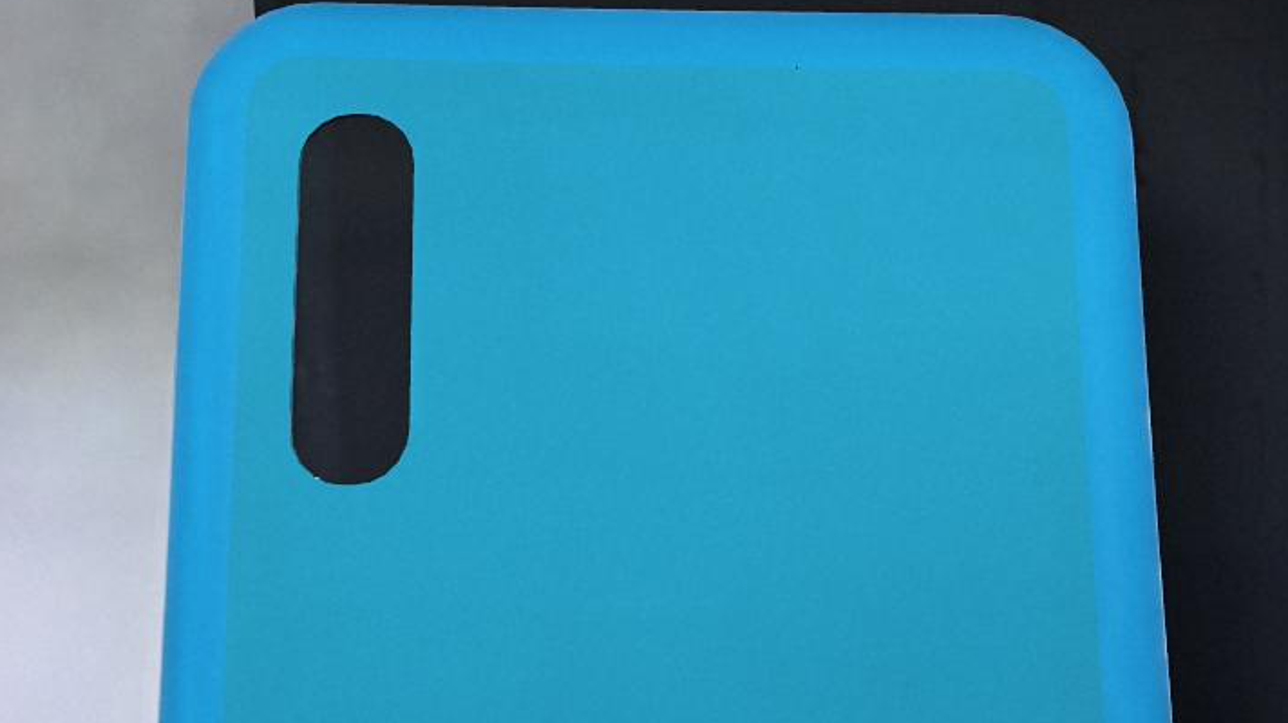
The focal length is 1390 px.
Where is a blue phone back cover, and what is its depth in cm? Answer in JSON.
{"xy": [691, 577], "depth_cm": 9.6}
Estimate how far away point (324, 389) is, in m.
0.16
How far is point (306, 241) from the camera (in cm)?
16.6
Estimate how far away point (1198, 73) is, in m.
0.14
